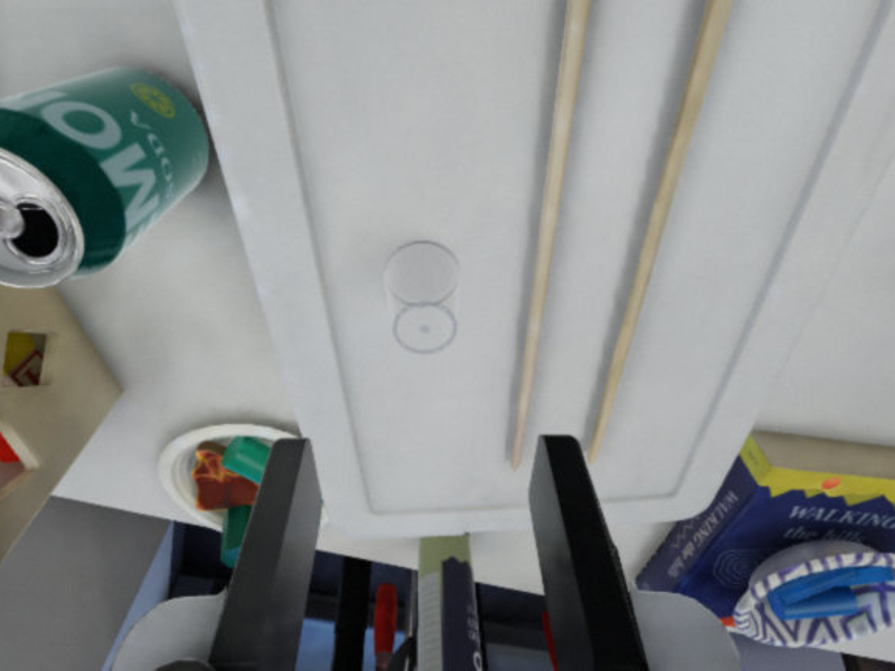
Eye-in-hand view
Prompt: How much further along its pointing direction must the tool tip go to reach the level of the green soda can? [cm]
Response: 9.8 centimeters

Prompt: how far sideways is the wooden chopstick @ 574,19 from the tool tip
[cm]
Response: 3.6 centimeters right

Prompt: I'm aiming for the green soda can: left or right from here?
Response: left

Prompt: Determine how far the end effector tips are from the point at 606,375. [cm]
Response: 13.1 centimeters

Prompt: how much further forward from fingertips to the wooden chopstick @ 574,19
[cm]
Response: 8.1 centimeters

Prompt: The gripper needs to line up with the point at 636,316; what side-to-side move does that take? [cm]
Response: 7.4 centimeters right

